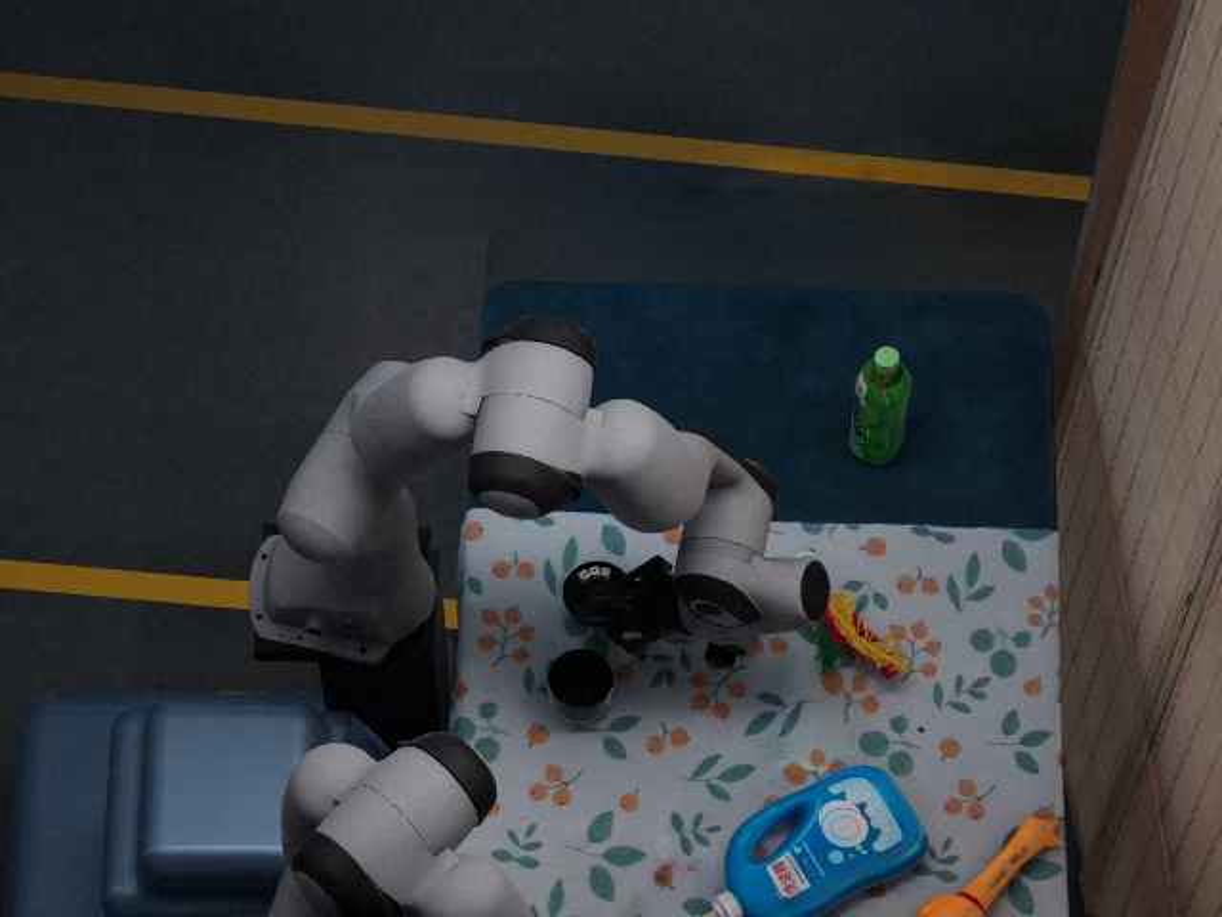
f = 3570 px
How wide should I open the fingers to get around the black round container located at x=590, y=692 in meters? 0.08
Along the viewing direction, how far away is the black round container located at x=590, y=692 in meters? 4.24
